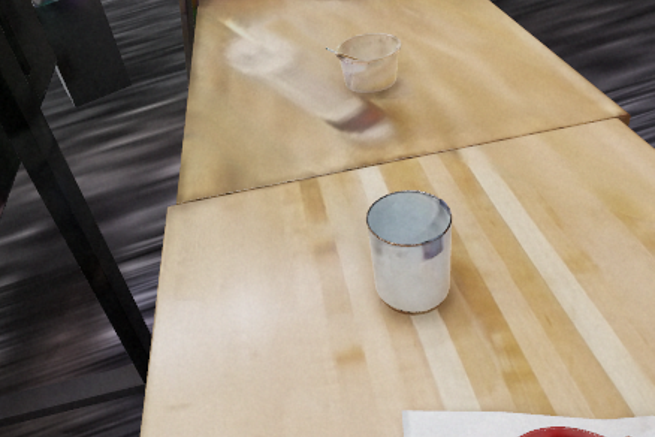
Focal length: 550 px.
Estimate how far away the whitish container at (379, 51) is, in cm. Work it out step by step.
True span ≈ 8.8 cm
Edges: (339, 62), (397, 62)
Span in pixels = 397 - 339 = 58 px
Depth = focal length * true span / span in pixels = 550 * 8.8 / 58 = 83.4 cm
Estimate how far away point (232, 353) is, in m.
0.517
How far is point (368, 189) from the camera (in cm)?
67.4
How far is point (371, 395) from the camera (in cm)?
45.8
